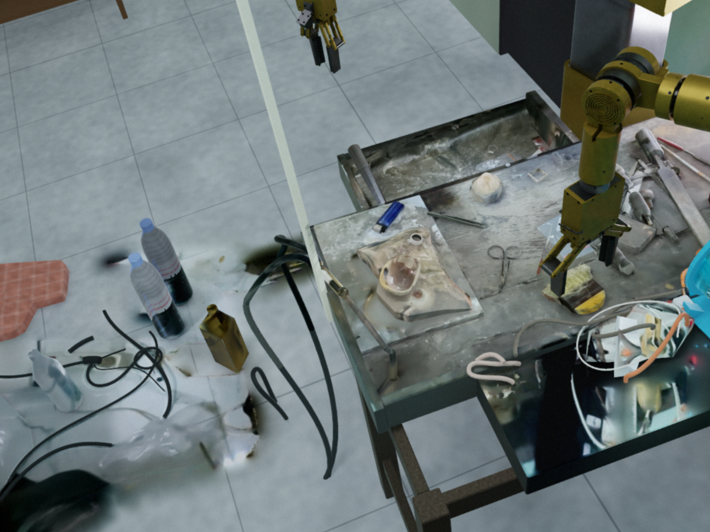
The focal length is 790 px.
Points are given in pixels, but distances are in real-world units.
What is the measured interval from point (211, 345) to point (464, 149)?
869mm

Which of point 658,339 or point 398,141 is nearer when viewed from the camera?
point 658,339

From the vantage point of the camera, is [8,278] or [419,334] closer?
[419,334]

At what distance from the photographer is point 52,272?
248.5 cm

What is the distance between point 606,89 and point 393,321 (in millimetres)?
542

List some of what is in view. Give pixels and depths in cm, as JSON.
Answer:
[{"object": "brush", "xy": [582, 300], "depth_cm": 133.5}]

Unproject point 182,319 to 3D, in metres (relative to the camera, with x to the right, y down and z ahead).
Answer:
(-0.503, 0.157, 2.294)

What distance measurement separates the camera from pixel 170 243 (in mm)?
2218

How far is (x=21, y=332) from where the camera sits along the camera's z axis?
7.794 feet

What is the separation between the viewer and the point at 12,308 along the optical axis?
2406 mm

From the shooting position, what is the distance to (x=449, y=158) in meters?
1.78

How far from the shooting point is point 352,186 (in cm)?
168.5

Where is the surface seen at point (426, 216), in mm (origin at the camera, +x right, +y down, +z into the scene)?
(138, -96, 1518)

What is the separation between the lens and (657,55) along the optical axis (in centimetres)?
161.8

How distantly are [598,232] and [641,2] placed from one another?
1.608 ft

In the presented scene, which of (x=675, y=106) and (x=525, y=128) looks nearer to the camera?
(x=675, y=106)

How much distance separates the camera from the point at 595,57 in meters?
1.61

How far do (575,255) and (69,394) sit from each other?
1.48m
